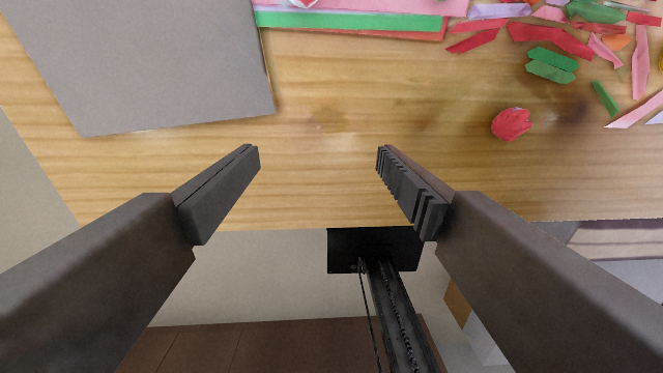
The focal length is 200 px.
> How far apart, point to point, are the long pink strip at <642, 63> and the long red strip at <563, 37> in cm? Just the number.
16.2
> I need to know: is the long pink strip at <642, 63> over 84 centimetres from the camera? True or false?
false
> Compute the depth of the green strip at <555, 58> in camera coordinates. Use cm. Just the number.
32.8
> How far away does the pink scrap at <549, 12> sit from the point where this was shot in cm? Just the number.
30.1
> Check which of point <655, 245> and the long red strip at <563, 37> is farther from the camera.
point <655, 245>
> Camera distance of point <408, 164> in cm? Just the number.
7.3
> Point <387, 311> — depth in cm? Just the number.
77.8
